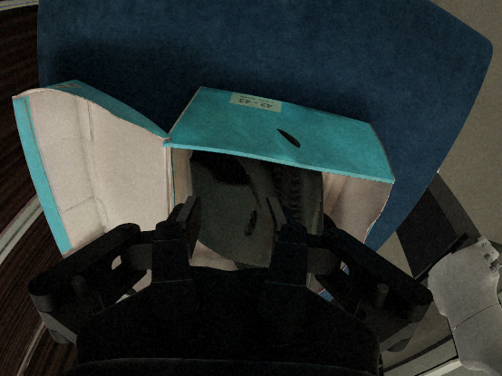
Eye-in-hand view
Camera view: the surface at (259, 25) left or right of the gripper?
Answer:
right
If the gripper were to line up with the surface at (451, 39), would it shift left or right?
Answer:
right
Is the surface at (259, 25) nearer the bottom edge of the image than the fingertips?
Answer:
no
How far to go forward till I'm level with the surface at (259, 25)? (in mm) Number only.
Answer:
115
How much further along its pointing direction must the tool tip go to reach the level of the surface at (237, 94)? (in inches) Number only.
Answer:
5.3
